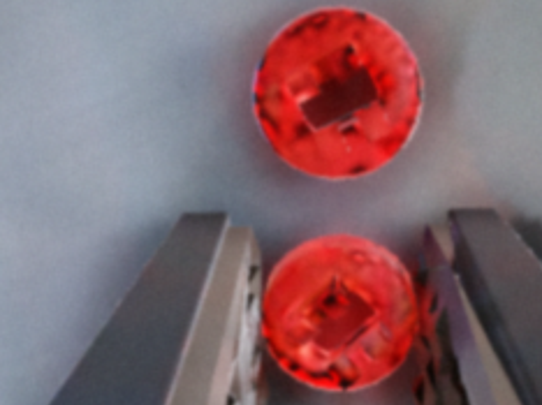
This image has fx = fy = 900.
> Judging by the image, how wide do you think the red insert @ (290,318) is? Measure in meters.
0.013
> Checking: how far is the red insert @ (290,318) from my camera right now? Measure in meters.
0.073
